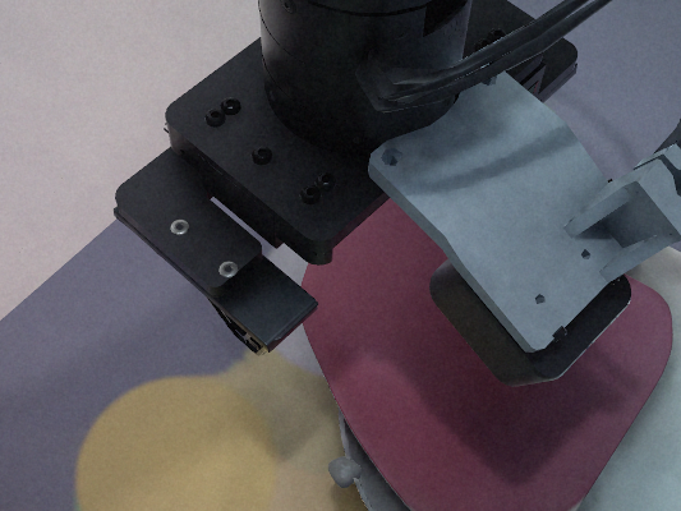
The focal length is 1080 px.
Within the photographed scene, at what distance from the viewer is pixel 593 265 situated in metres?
0.29

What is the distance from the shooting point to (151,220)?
31.7 cm

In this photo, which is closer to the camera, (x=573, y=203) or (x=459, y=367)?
(x=573, y=203)

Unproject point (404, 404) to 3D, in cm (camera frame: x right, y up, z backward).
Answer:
(2.1, -5.0, -36.4)

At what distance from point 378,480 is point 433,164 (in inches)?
4.74

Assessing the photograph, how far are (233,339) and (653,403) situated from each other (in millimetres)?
152

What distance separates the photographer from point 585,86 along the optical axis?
46.2cm

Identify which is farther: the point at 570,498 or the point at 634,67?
the point at 634,67

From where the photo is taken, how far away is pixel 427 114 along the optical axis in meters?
0.30

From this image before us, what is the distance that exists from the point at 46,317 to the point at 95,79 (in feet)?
0.38

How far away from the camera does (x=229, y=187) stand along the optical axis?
306 mm

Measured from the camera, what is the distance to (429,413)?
0.36 metres

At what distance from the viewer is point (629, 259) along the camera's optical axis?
289 millimetres

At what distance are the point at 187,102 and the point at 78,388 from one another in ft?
0.42

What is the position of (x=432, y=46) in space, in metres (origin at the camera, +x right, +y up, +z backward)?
(0.023, 0.053, -0.274)

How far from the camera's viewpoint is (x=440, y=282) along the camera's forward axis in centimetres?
30.1

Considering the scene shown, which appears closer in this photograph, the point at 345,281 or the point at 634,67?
the point at 345,281

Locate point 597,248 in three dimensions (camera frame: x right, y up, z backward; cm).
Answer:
(7.0, 0.2, -29.6)

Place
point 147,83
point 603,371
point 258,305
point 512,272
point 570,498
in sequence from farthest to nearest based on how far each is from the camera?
point 147,83, point 603,371, point 570,498, point 258,305, point 512,272

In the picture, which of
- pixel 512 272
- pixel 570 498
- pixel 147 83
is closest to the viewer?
pixel 512 272

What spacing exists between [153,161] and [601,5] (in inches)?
5.59

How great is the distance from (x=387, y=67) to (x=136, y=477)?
0.18 metres

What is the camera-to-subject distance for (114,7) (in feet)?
1.59
